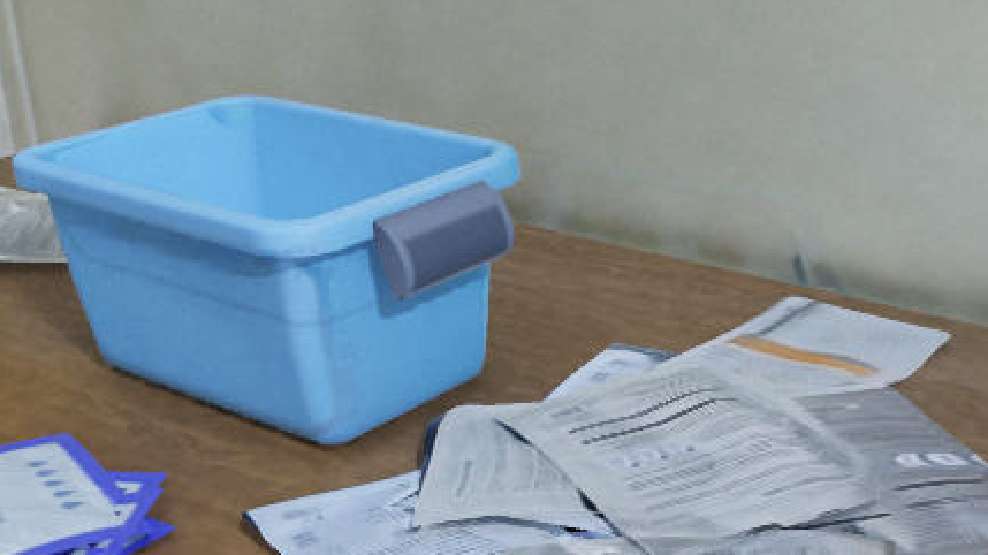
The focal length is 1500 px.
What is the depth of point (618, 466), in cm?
69.6
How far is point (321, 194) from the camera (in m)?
0.893
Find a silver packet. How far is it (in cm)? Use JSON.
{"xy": [685, 477], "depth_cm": 68.7}
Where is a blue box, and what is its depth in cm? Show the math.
Position in the image: (210, 256)
Edge pixels: (55, 223), (487, 306)
Size in the image = √((487 − 55)² + (306 − 223)²) = 440 px
Physical size ≈ 23.7 cm
Distance from the camera = focal length × physical size / size in the image = 1500 × 23.7 / 440 = 80.8 cm
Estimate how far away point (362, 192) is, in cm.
87.3
